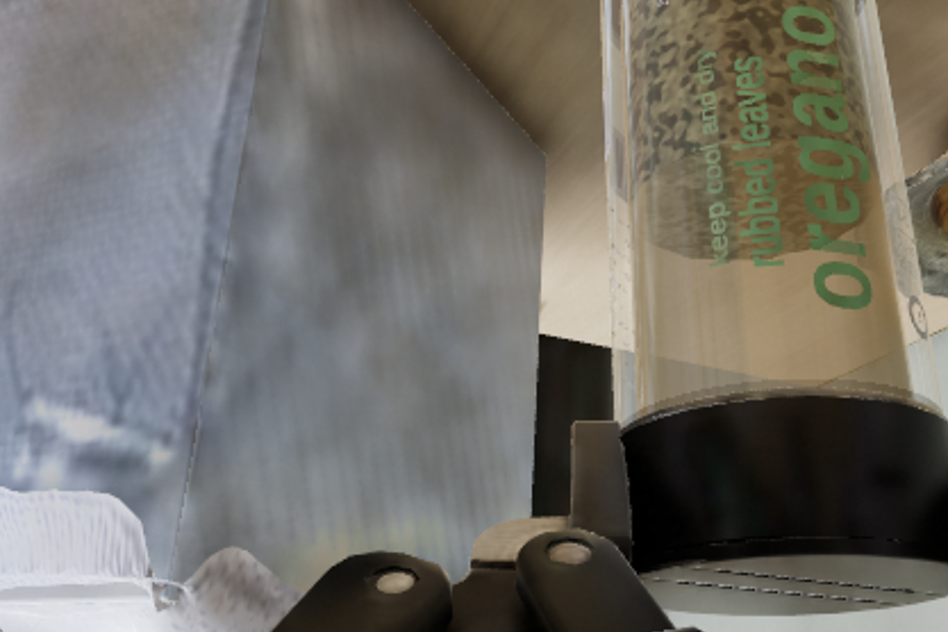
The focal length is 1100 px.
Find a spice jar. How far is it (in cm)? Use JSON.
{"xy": [694, 98], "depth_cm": 16.2}
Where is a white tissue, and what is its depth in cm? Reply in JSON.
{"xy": [28, 542], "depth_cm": 16.3}
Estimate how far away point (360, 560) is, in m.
0.117
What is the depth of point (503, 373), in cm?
25.4
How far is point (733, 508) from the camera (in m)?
0.135
